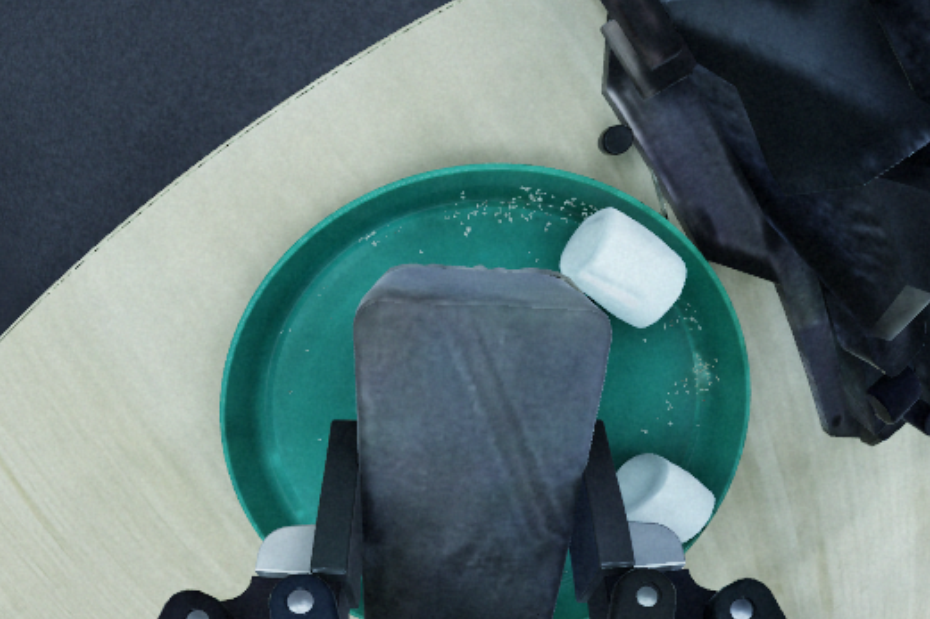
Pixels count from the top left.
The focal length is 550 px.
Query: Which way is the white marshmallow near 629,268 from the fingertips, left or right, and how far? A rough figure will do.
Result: 5 centimeters right
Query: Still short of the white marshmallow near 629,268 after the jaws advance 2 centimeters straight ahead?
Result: Yes
